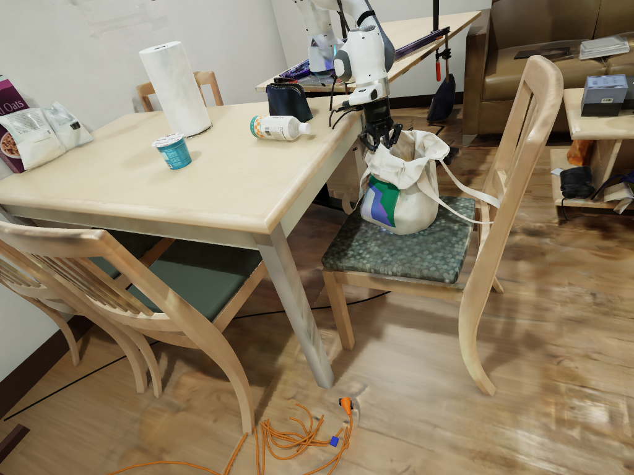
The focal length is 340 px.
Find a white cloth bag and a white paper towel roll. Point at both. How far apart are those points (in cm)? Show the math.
White cloth bag: pixel (400, 197), depth ≈ 96.9 cm
White paper towel roll: pixel (160, 65), depth ≈ 108.8 cm
Offset across the image ≈ 85.2 cm
Depth offset = 108.8 - 96.9 = 11.9 cm
Distance = √(offset across the image² + depth offset²) = √(85.2² + 11.9²) = 86.0 cm
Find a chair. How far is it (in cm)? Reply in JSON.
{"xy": [189, 294], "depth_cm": 105.5}
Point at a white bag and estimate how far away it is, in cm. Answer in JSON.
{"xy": [43, 140], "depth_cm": 133.4}
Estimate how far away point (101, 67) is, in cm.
166.5
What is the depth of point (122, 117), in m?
1.720
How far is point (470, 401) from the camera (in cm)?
107.7
